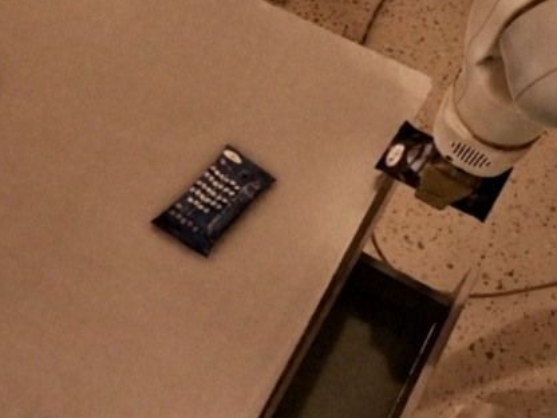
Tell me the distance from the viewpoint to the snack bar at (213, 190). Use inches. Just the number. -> 30.1
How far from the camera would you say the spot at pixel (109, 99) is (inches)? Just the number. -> 32.4
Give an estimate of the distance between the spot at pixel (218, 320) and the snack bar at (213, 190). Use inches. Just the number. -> 5.3
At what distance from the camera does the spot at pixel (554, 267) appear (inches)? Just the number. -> 67.9
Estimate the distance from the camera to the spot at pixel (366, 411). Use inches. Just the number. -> 47.0
